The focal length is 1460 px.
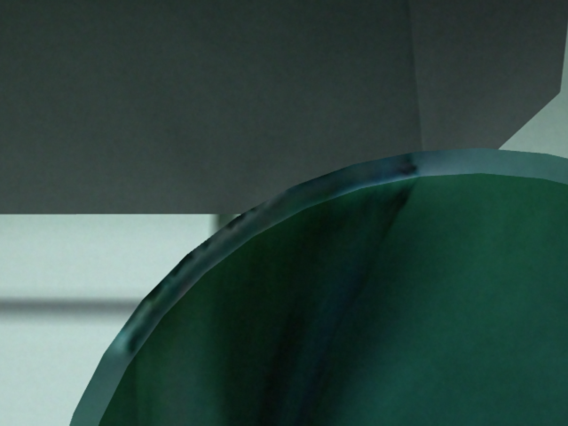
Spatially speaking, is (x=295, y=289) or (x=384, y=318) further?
(x=384, y=318)

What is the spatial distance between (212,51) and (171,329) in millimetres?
145

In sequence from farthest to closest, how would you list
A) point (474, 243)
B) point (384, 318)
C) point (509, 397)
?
1. point (509, 397)
2. point (384, 318)
3. point (474, 243)

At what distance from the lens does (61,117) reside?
0.591 meters

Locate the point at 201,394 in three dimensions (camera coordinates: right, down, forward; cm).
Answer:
(-2.6, 5.7, 45.8)

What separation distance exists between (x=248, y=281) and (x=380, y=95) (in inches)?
5.84

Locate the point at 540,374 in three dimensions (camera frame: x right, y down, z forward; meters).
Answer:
(0.095, 0.060, 0.539)

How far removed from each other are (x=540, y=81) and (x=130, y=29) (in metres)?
0.217

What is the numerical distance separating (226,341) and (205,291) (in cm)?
3.5

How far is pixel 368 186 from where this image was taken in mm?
416

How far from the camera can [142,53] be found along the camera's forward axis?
1.754 feet

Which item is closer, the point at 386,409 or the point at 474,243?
the point at 474,243

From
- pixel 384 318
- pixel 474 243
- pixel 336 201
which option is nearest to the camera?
pixel 336 201

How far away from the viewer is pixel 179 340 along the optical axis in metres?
0.426

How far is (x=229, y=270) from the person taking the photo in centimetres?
42.1

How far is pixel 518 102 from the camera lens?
65.2 centimetres

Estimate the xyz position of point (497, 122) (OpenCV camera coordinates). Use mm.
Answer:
(95, -40, 651)

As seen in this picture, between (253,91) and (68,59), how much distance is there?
2.81 inches

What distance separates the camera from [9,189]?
2.192 ft

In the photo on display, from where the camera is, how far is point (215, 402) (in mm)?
470

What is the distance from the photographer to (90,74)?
55.3 cm

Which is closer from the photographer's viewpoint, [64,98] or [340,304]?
[340,304]

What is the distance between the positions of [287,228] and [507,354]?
0.472 ft
